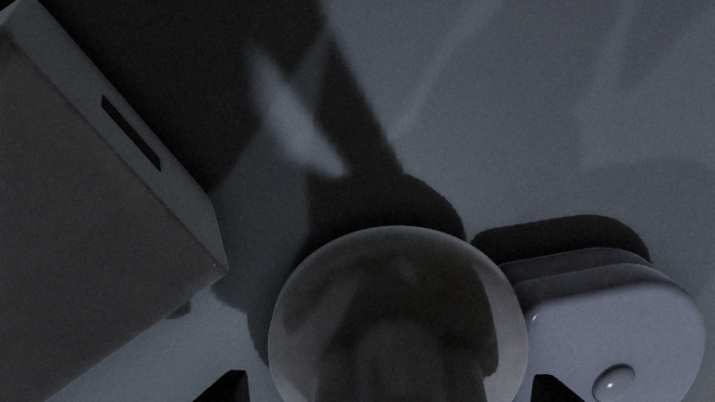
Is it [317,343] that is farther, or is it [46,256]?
[317,343]

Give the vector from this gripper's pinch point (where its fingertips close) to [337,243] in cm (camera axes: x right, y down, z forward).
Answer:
(-0.9, -2.6, 1.0)

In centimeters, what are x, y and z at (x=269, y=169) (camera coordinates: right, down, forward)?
(-1.6, -0.6, 12.2)

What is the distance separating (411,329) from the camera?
4.47 inches

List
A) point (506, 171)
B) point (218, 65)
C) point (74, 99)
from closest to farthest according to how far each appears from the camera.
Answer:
point (74, 99) → point (218, 65) → point (506, 171)

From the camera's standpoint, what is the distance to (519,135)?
5.30 inches

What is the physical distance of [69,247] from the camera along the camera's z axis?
8.8 cm

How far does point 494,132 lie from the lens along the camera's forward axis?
0.133 metres

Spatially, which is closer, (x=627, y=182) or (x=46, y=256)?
(x=46, y=256)

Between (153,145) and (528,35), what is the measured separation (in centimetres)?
7.0

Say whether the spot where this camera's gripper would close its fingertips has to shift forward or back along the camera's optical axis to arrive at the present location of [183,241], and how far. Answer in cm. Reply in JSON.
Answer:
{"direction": "back", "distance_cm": 2.2}

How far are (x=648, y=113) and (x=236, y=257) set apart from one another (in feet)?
0.293

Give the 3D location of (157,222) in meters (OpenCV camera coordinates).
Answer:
(-0.026, 0.003, 0.090)

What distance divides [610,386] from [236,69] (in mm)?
102

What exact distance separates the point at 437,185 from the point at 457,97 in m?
0.018

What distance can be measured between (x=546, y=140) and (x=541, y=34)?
0.022 m

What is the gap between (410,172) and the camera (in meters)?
0.131

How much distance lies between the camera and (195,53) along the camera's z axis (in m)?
0.110

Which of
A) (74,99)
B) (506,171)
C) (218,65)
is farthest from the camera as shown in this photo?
(506,171)

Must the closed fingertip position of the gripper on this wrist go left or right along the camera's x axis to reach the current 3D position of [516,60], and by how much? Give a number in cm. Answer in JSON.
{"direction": "right", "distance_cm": 2.4}

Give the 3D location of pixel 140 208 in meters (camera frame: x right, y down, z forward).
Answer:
(-0.028, 0.001, 0.089)

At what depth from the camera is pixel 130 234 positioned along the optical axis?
9.0 centimetres

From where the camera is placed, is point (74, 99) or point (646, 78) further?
point (646, 78)

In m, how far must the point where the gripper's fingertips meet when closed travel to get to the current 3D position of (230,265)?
0.039

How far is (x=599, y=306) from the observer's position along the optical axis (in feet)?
0.451

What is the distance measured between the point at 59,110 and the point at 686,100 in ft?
0.402

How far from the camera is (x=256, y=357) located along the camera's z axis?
0.139 metres
